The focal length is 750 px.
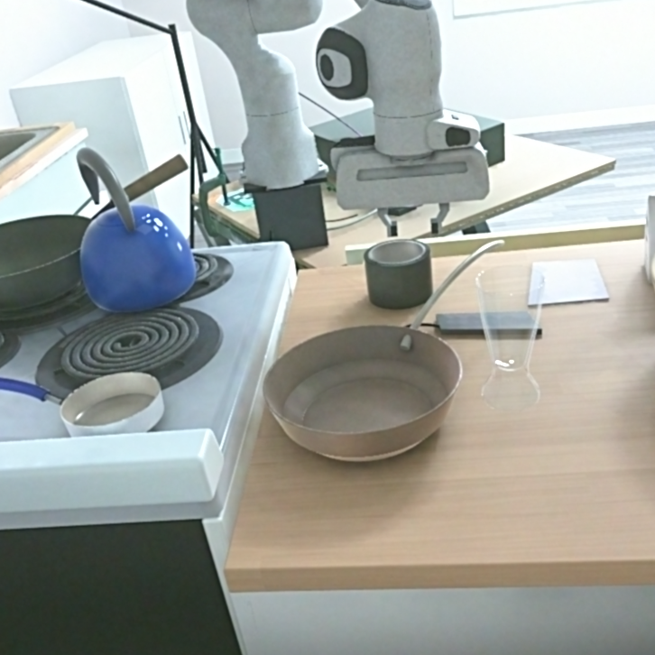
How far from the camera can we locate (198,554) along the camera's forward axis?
724mm

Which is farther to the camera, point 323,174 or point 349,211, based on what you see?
point 349,211

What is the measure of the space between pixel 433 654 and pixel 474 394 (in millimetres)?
280

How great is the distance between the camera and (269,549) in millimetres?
660

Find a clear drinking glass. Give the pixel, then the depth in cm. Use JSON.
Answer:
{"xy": [504, 290], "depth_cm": 78.7}

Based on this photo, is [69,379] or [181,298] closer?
[69,379]

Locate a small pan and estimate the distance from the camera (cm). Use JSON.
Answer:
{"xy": [139, 392], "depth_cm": 84.7}

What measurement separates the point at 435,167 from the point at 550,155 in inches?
41.30

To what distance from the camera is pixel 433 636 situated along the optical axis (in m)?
0.671

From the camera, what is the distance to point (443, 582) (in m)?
0.627

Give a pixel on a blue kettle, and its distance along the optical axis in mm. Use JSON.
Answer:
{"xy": [158, 251], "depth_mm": 1001}

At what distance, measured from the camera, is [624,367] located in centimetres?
83.4

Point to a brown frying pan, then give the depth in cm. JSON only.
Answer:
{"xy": [347, 403], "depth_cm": 83.6}

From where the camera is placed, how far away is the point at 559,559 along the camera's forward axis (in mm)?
604

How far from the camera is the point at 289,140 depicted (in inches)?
59.26

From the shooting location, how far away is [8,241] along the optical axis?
1211mm

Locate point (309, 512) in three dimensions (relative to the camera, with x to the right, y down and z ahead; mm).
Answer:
(-17, 173, 696)

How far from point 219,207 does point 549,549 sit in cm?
145.7

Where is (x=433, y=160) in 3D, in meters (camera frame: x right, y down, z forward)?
(0.135, -0.212, 0.963)

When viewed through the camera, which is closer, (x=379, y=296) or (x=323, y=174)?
(x=379, y=296)

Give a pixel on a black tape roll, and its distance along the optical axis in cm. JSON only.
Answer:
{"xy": [396, 259], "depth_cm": 107.7}

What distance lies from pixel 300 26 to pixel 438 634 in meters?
1.137
